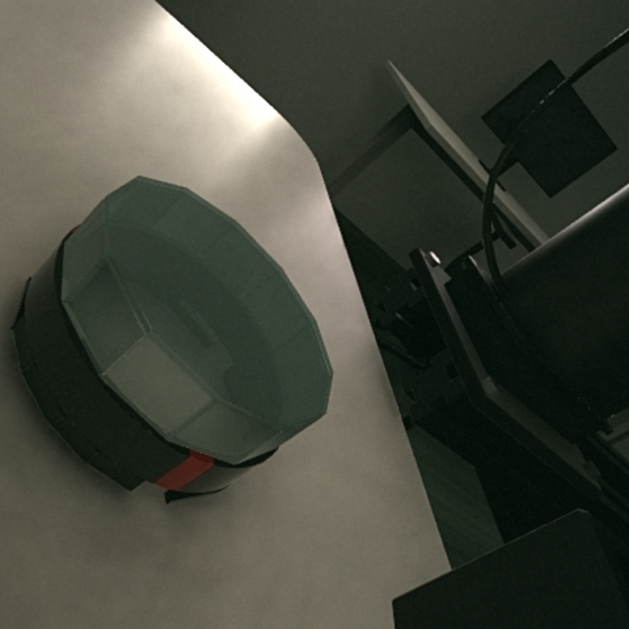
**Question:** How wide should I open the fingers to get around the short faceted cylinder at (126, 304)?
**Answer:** ~81 mm

